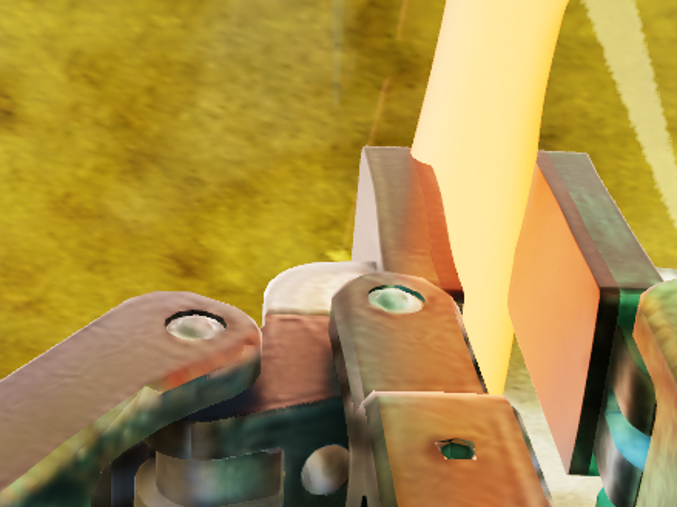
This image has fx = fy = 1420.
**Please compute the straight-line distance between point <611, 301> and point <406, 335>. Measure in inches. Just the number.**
1.0

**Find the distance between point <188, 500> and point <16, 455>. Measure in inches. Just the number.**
1.0

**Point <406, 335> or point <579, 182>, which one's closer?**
point <406, 335>

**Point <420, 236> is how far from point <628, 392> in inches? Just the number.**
1.1

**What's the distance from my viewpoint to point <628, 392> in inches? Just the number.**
5.3

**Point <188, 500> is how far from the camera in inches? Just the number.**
4.9

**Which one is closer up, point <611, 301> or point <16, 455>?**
point <16, 455>

